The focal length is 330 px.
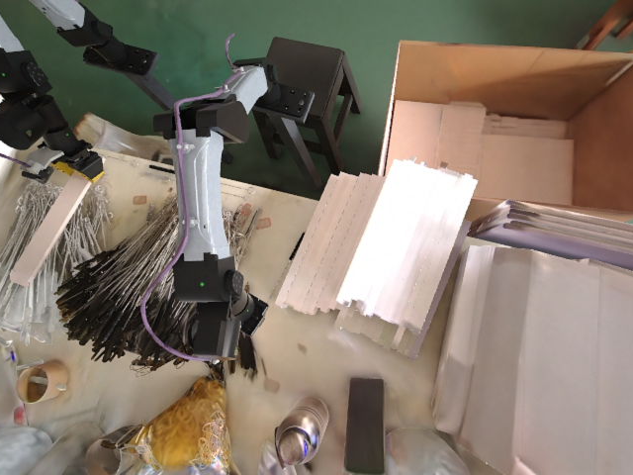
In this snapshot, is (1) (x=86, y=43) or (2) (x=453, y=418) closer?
(2) (x=453, y=418)

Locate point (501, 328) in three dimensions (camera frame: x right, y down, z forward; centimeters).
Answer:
(31.9, 15.6, 55.3)

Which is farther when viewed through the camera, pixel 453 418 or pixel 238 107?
pixel 453 418

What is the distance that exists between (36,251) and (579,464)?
3.630 feet

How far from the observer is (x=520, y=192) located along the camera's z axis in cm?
102.0

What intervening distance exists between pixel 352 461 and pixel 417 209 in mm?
489

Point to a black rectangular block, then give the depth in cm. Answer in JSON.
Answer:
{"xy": [364, 439], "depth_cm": 63.0}

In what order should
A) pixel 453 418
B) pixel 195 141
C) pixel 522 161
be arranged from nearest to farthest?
pixel 195 141
pixel 453 418
pixel 522 161

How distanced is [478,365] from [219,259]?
482 mm

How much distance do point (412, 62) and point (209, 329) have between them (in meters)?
0.91

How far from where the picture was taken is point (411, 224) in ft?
2.09

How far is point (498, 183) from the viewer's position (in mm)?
1036

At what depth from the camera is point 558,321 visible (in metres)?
0.51

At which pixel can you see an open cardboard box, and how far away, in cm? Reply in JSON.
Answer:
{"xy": [604, 124], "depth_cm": 88.5}

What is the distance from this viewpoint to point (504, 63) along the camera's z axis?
892 mm

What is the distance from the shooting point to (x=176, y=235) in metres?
0.77

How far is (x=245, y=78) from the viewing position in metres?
0.63

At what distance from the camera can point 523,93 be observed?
985mm

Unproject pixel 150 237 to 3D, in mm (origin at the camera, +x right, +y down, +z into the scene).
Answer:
(-382, -1, 795)
